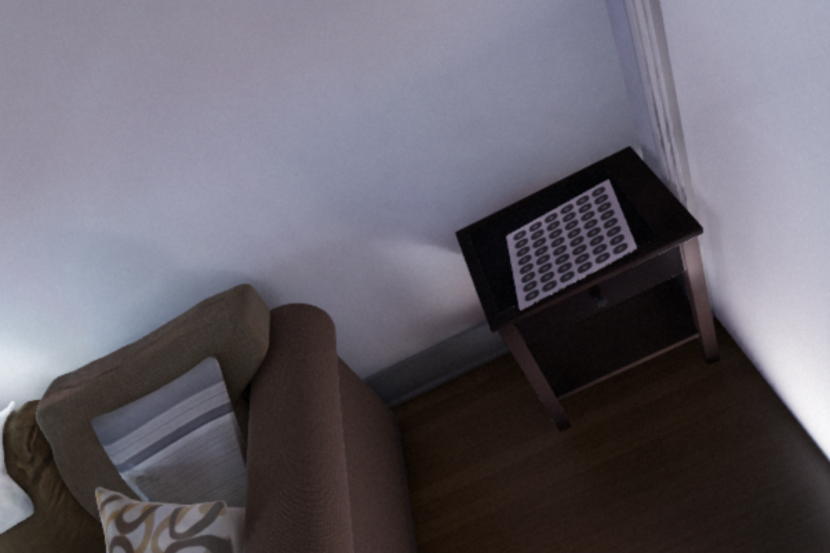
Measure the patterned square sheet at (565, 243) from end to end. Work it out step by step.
Physical size ≈ 31.8 cm
Endpoints: (512, 272), (622, 214)
Size in the image = √((622 − 512)² + (272 − 214)²) = 124 px
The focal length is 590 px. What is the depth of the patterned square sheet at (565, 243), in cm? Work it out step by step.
Depth = focal length × physical size / size in the image = 590 × 31.8 / 124 = 151.3 cm
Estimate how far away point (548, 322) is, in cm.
152.9
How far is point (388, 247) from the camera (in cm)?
176.9
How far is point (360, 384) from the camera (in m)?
1.904
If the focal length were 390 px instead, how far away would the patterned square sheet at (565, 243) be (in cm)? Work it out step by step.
Depth = focal length × physical size / size in the image = 390 × 31.8 / 124 = 100.0 cm
